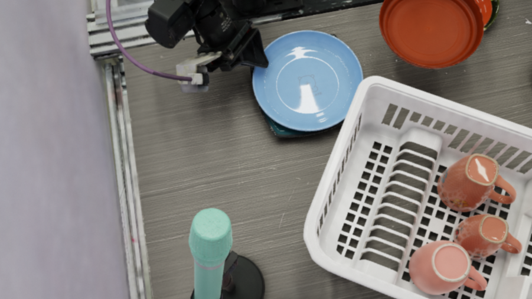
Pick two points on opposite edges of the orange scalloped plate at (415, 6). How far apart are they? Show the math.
Actual size ~ 17.4 cm
Edge pixels: (379, 17), (483, 30)
Size in pixels = sqrt((483 - 379)**2 + (30 - 17)**2) = 105 px
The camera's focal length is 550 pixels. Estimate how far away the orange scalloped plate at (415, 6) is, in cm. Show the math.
Distance from the camera = focal length * actual size / size in pixels = 550 * 17.4 / 105 = 91.1 cm
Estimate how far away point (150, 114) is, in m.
1.004
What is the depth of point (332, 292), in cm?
90.5
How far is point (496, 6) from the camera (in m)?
1.034
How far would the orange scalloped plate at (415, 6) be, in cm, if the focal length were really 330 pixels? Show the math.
Distance from the camera = focal length * actual size / size in pixels = 330 * 17.4 / 105 = 54.7 cm
